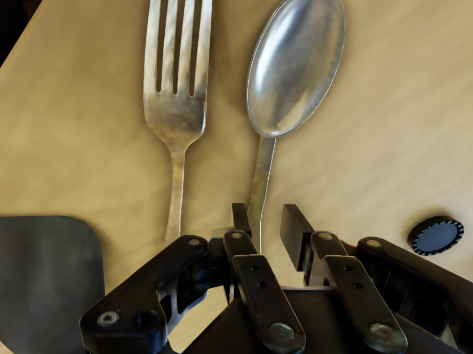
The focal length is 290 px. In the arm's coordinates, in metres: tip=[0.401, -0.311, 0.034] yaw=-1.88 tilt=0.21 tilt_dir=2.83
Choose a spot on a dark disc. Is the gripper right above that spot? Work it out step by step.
Dark disc: pixel (426, 232)
Spot straight below the gripper: (260, 210)
Error right in the picture ≈ 0.110 m
Error up in the picture ≈ -0.014 m
Picture right, in the arm's axes = (cos(yaw), sin(yaw)) = (cos(-1.88), sin(-1.88)) = (-0.304, -0.953)
Picture up, in the arm's axes = (-sin(yaw), cos(yaw)) = (0.953, -0.304)
Move = error right × picture right + error up × picture up = 0.110 × (-0.304, -0.953) + (-0.014) × (0.953, -0.304) = (-0.047, -0.101) m
New position = tip + move = (0.401, -0.311) + (-0.047, -0.101) = (0.354, -0.412) m
Length of the move = √((-0.047)² + (-0.101)²) = 0.111 m
Lined up (within 0.02 m)? 0.111 ≥ 0.02, so no
